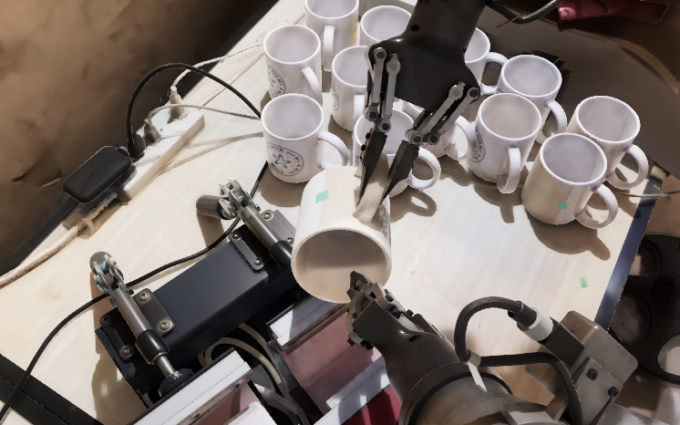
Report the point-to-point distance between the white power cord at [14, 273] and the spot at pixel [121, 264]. 5.3 inches
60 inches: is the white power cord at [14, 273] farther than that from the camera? No
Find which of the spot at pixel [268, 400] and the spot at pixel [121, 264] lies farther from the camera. The spot at pixel [121, 264]
